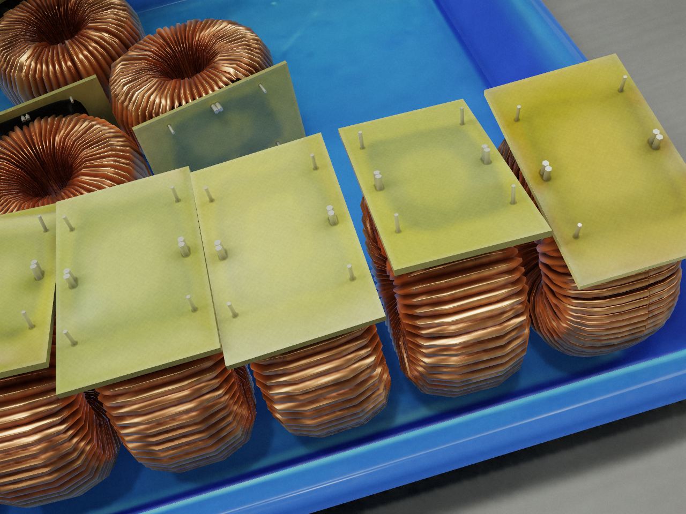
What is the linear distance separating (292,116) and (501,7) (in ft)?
0.258

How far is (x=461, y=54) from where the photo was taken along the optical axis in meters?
0.265

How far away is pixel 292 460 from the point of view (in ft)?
0.590

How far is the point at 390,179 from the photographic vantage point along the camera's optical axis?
155 mm

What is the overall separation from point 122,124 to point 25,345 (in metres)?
0.116

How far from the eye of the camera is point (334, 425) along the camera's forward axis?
0.159m

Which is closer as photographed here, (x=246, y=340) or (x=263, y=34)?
(x=246, y=340)

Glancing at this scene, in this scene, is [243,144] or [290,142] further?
[243,144]

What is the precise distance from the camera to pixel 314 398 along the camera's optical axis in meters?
0.150

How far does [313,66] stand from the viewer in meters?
0.272

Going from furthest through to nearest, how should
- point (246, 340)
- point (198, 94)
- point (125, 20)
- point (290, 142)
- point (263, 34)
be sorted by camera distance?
point (263, 34), point (125, 20), point (198, 94), point (290, 142), point (246, 340)

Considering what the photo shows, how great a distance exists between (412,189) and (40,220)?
8.0 centimetres

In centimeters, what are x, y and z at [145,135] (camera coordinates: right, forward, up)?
(-5.8, 21.9, 3.6)

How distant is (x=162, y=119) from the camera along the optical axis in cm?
21.8

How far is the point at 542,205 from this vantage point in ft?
0.479

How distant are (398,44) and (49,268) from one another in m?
0.165

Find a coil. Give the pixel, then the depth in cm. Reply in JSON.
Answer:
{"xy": [282, 281], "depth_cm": 14.2}

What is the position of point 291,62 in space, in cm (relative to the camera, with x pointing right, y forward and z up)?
(-1.9, 27.6, 7.2)
